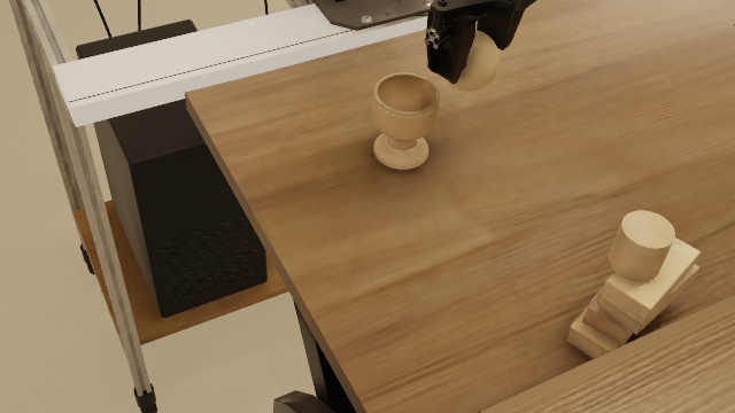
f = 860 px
Give me the width of the wooden cup near column 400, row 123, please. Give it in mm. Just the number.
Answer:
44
What is the Euclidean distance between the light wooden cylinder near column 649, row 232 and the wooden cup near column 400, row 123 in mm? Just the number.
Answer:
191
Check the length of the wooden cup near column 400, row 123. Give it in mm. Just the number.
Answer:
70
How wide is the light wooden cylinder near column 649, row 232 where the fingers would close on it in mm? Just the number.
Answer:
29
